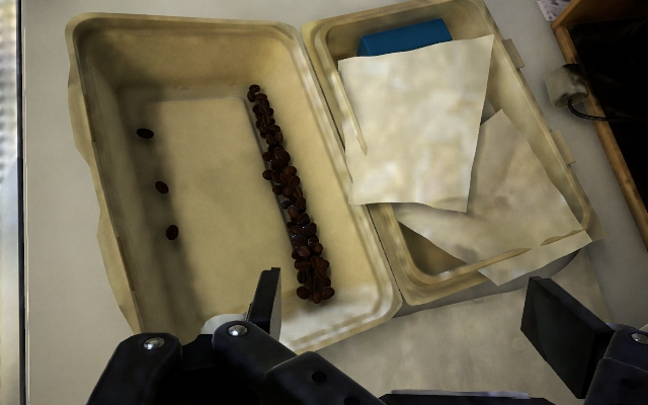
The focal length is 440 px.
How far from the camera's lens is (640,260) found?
363 mm

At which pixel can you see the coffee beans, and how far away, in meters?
(293, 194), 0.328 meters

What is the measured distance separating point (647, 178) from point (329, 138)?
0.900 ft

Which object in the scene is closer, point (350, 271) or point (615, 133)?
point (350, 271)

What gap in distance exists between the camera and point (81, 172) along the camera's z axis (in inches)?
12.86

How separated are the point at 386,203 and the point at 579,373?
0.622 feet

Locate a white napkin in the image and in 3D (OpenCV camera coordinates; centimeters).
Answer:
(442, 143), at (8.3, -4.1, 30.9)

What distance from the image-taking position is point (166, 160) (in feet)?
1.010

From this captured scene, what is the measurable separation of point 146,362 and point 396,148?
0.244 metres

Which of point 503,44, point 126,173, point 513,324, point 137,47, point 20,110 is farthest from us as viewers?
point 20,110

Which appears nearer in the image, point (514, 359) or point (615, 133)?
point (514, 359)

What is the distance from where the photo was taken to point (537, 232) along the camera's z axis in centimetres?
31.1

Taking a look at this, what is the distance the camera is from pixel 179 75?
1.098 ft

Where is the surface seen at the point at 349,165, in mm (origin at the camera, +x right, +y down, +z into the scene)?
(18, -26, 314)

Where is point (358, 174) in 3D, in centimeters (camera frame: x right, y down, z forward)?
(2.5, -2.0, 31.2)

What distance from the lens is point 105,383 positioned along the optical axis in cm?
8.8

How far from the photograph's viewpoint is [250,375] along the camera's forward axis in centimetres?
9.3

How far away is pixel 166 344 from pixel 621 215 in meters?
0.396

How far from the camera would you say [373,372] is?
1.010 ft
